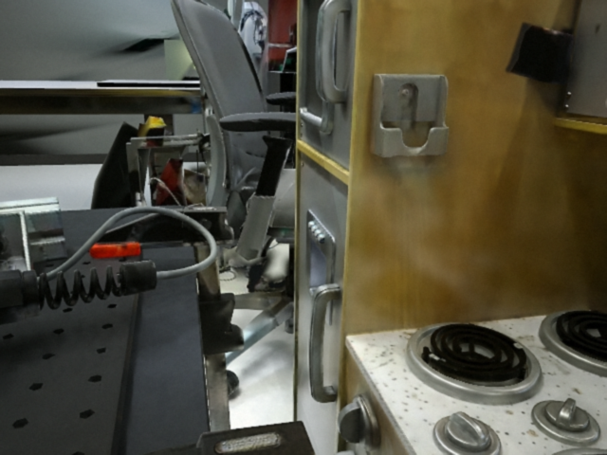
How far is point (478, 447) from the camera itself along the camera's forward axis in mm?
391

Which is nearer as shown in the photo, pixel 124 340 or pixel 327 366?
pixel 124 340

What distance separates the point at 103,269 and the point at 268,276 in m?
1.767

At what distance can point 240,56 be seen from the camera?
1.531 meters

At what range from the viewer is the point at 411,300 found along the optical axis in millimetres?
570

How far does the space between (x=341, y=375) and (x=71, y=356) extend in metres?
0.385

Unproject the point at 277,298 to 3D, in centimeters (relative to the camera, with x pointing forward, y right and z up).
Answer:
(155.3, -8.2, -22.1)

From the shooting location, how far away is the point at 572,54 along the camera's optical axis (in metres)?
0.520

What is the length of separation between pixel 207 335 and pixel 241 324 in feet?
4.367

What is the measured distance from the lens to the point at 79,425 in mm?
203

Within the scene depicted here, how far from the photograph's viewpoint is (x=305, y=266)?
2.475 ft

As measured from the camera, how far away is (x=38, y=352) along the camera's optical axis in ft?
0.830

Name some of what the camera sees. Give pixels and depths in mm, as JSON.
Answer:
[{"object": "grey cable", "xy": [102, 229], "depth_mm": 331}, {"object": "stove knob", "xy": [561, 411], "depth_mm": 418}, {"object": "oven knob", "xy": [355, 421], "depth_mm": 498}]

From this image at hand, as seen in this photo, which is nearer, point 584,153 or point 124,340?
point 124,340

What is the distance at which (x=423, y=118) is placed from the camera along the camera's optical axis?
0.497 metres

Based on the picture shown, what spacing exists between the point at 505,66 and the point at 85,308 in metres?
0.450

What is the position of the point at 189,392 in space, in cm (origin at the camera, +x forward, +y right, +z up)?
(24.4, -5.6, -8.1)

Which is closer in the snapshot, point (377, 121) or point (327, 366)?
point (377, 121)
